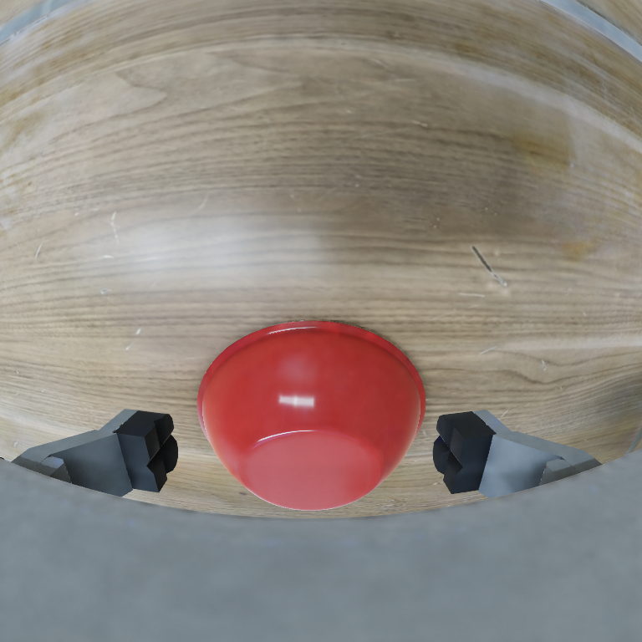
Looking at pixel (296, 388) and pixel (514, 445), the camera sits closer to pixel (514, 445).
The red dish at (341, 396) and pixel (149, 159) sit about one hundred sixty-five millimetres from each other.
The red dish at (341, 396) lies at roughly one hundred sixty-eight millimetres from the camera.
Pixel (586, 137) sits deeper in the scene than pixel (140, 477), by sixty-six millimetres.
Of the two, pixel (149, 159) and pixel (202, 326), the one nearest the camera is pixel (149, 159).
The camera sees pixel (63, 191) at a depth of one hundred forty-three millimetres.
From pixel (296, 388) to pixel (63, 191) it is one hundred eighty-seven millimetres.
